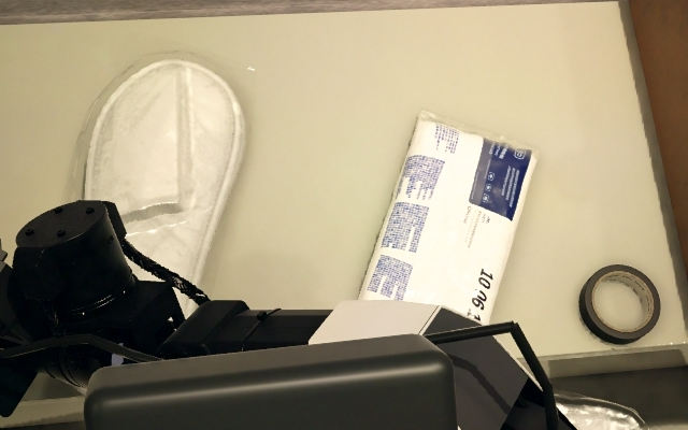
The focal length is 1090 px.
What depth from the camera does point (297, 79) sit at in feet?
3.048

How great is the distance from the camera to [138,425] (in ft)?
0.998

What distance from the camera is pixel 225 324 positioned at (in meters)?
0.643

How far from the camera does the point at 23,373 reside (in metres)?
0.758

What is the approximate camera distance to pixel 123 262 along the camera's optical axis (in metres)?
0.675

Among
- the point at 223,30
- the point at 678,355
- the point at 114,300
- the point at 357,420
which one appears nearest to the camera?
the point at 357,420

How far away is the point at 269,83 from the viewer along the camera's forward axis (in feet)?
3.034

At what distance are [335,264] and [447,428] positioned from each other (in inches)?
21.72

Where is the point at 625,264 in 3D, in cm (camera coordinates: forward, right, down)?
(89.7, 23.1, 4.1)

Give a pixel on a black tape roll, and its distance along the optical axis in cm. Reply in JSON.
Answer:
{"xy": [622, 275], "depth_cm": 88.0}

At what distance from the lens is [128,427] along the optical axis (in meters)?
0.304

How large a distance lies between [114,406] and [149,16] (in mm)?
707

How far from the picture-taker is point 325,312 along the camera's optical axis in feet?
2.034

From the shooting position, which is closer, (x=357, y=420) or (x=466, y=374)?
(x=357, y=420)

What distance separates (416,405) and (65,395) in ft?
1.802

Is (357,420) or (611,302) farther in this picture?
(611,302)

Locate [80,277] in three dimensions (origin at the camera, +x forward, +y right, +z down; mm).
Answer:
(652, -157, 38)

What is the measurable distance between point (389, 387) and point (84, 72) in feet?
2.162
